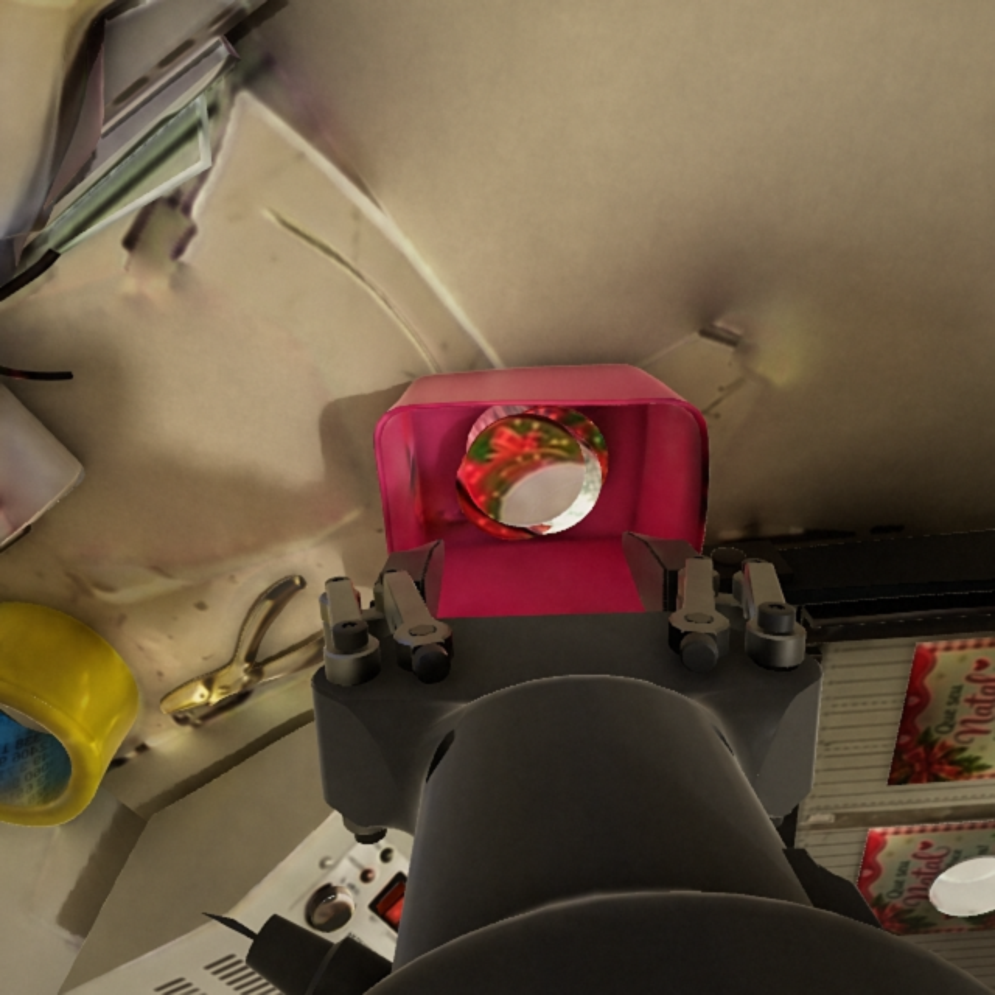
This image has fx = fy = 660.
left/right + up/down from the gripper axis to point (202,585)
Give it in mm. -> In the tool frame, pointing the fingers straight at point (202,585) calls for a shift of 168 millimetres left and 55 millimetres down.
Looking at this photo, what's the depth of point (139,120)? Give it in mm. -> That's 241 millimetres.
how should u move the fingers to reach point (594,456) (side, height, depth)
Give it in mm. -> Approximately 30 millimetres right, 21 millimetres up and 60 millimetres forward.
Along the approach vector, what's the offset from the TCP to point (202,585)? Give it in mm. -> Roughly 103 millimetres.
